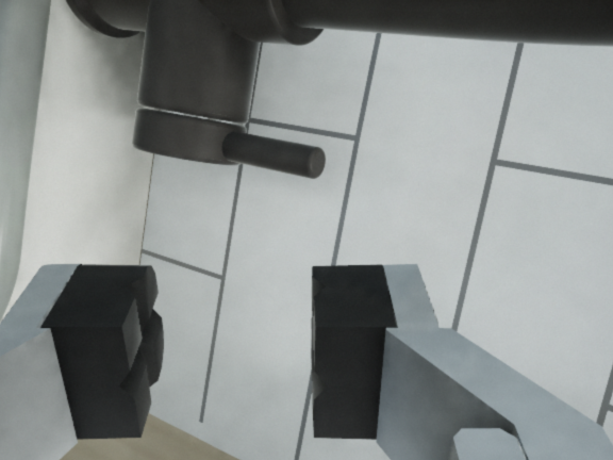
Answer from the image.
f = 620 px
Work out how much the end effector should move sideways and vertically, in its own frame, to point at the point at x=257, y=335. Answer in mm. 3 mm to the left / 64 mm down
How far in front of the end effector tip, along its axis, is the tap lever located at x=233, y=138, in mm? Approximately 70 mm
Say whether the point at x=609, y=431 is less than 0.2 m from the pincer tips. Yes
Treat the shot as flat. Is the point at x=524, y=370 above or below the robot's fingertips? Below
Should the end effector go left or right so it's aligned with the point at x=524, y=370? Right
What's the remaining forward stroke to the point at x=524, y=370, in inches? Approximately 1.6 in
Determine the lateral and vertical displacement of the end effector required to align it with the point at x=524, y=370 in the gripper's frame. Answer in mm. 64 mm to the right / 47 mm down
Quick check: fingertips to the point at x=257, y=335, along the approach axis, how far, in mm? Approximately 77 mm
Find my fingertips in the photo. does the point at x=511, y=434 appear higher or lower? Lower
